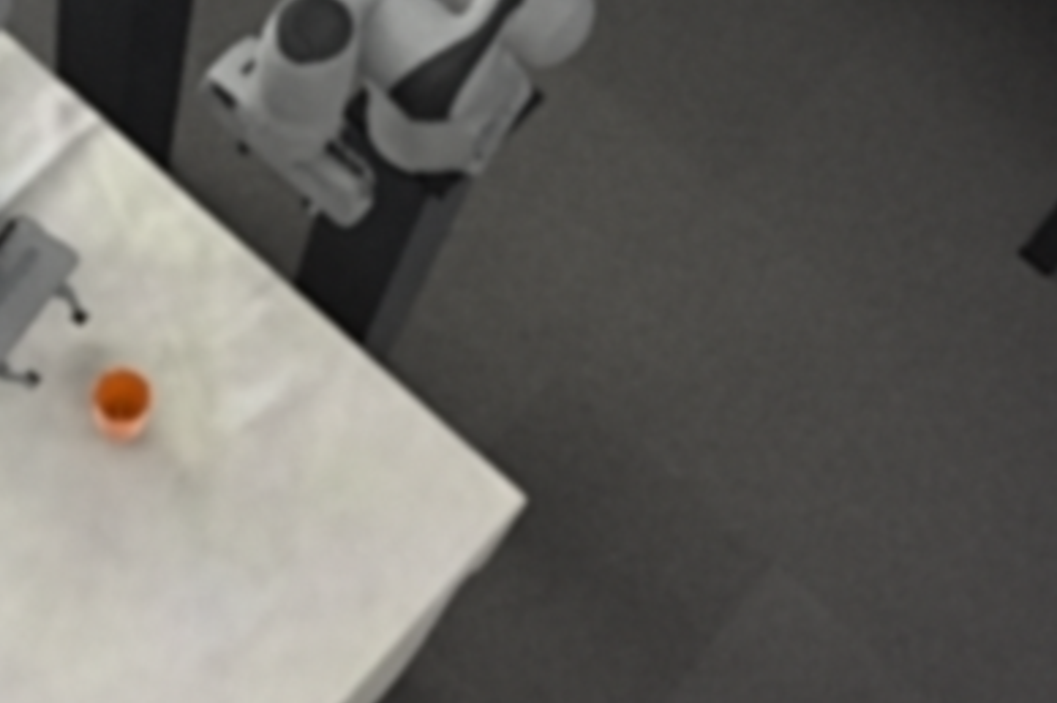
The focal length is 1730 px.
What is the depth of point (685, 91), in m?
3.190
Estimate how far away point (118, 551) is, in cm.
193.0
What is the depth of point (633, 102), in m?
3.163
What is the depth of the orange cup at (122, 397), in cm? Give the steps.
Physical size ≈ 7.9 cm
Opposite edges: (109, 437), (131, 371)
Size in the image = √((131 − 109)² + (437 − 371)²) = 70 px
Distance from the camera = focal length × physical size / size in the image = 1730 × 7.9 / 70 = 195.2 cm
